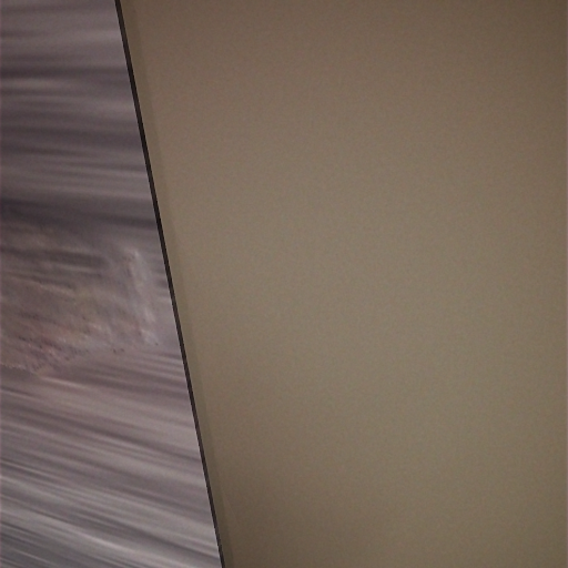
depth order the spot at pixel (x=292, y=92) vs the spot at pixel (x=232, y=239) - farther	The spot at pixel (x=232, y=239).
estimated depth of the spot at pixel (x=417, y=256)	155 millimetres.
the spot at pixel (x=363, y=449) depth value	185 millimetres.
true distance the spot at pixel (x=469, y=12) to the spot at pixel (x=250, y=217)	62 millimetres.
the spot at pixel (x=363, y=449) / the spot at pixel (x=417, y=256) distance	54 millimetres.
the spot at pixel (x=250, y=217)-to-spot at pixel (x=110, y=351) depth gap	38 millimetres.
